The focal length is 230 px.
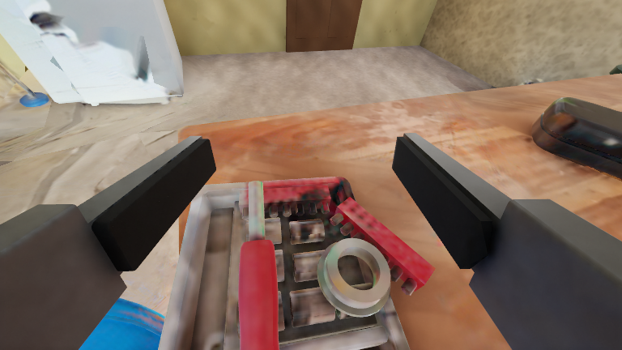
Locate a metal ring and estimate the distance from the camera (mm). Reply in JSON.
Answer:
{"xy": [381, 288], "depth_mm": 114}

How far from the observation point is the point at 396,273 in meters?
0.127

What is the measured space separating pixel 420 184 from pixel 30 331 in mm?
76

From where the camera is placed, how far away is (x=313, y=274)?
13.1 cm

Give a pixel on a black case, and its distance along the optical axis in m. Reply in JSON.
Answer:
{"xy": [574, 130], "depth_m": 0.252}

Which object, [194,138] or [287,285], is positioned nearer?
[194,138]

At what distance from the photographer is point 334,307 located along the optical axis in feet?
0.384

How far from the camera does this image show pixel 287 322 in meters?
0.124

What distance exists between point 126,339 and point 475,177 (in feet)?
0.967

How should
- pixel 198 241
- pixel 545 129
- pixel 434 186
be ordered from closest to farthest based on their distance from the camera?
pixel 434 186, pixel 198 241, pixel 545 129

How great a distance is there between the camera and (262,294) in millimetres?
97

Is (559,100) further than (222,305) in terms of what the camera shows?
Yes

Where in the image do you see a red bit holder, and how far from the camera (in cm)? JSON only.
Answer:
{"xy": [396, 249], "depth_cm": 13.3}

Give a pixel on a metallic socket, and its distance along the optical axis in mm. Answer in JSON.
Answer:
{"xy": [310, 299], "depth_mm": 118}

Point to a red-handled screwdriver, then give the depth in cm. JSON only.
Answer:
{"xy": [254, 258], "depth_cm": 10.2}

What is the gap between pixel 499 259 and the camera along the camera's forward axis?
3.9cm

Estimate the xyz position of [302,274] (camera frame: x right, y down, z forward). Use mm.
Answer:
(-5, 56, 130)

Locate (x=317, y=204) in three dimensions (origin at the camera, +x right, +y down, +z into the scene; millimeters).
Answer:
(5, 22, 172)

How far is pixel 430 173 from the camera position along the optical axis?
0.056m

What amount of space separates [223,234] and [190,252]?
0.032 meters

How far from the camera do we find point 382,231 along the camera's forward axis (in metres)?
0.140

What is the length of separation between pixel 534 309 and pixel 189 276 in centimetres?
14.1
